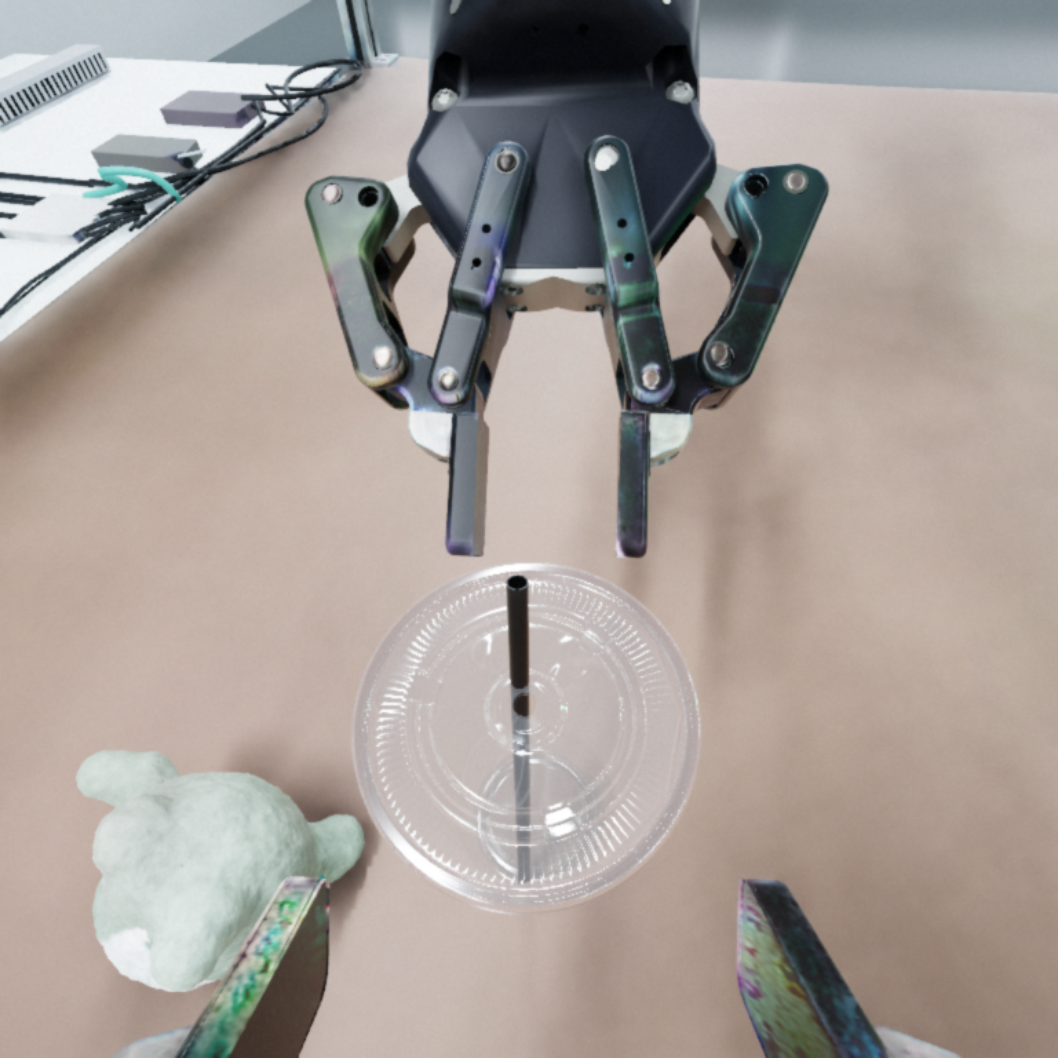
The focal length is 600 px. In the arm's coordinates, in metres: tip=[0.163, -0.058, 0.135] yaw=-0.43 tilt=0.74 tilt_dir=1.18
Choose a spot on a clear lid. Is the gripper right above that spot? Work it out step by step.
Clear lid: pixel (517, 777)
Where the gripper would land: (548, 947)
Error right in the image: about -0.006 m
Error up in the image: about 0.032 m
Image right, in the arm's axes = (cos(yaw), sin(yaw)) = (cos(-0.43), sin(-0.43)) = (0.909, -0.417)
Image up, in the arm's axes = (-sin(yaw), cos(yaw)) = (0.417, 0.909)
Move = error right * image right + error up * image up = -0.006 * (0.909, -0.417) + 0.032 * (0.417, 0.909) = (0.008, 0.032) m
Target = tip + move = (0.163, -0.058) + (0.008, 0.032) = (0.171, -0.026) m
Length of the move = sqrt(0.008^2 + 0.032^2) = 0.033 m
Lined up (within 0.02 m)? 0.033 >= 0.02, so no
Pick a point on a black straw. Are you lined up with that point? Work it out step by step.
Black straw: pixel (520, 666)
Where the gripper would land: (548, 947)
Error right in the image: about -0.005 m
Error up in the image: about 0.059 m
Image right, in the arm's axes = (cos(yaw), sin(yaw)) = (cos(-0.43), sin(-0.43)) = (0.909, -0.417)
Image up, in the arm's axes = (-sin(yaw), cos(yaw)) = (0.417, 0.909)
Move = error right * image right + error up * image up = -0.005 * (0.909, -0.417) + 0.059 * (0.417, 0.909) = (0.020, 0.056) m
Target = tip + move = (0.163, -0.058) + (0.020, 0.056) = (0.183, -0.002) m
Length of the move = sqrt(0.020^2 + 0.056^2) = 0.059 m
Lined up (within 0.02 m)? 0.059 >= 0.02, so no
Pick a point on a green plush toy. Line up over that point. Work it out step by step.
Green plush toy: pixel (178, 841)
Where the gripper would land: (548, 947)
Error right in the image: about -0.129 m
Error up in the image: about 0.028 m
Image right, in the arm's axes = (cos(yaw), sin(yaw)) = (cos(-0.43), sin(-0.43)) = (0.909, -0.417)
Image up, in the arm's axes = (-sin(yaw), cos(yaw)) = (0.417, 0.909)
Move = error right * image right + error up * image up = -0.129 * (0.909, -0.417) + 0.028 * (0.417, 0.909) = (-0.106, 0.079) m
Target = tip + move = (0.163, -0.058) + (-0.106, 0.079) = (0.057, 0.021) m
Length of the move = sqrt((-0.106)^2 + 0.079^2) = 0.132 m
Lined up already (within 0.02 m)? 0.132 >= 0.02, so no
